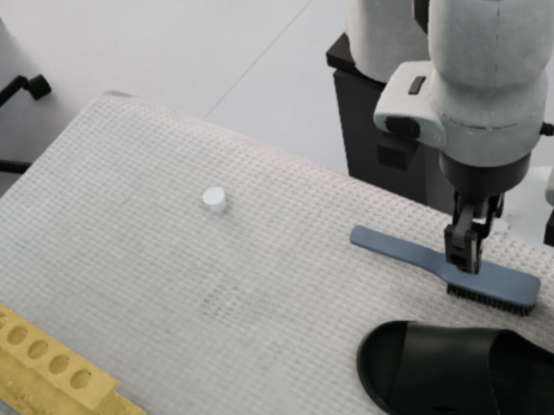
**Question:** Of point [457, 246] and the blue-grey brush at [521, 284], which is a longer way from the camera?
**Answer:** the blue-grey brush at [521, 284]

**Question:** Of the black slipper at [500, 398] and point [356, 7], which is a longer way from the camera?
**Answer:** point [356, 7]

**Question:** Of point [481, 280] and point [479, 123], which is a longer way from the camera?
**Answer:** point [481, 280]

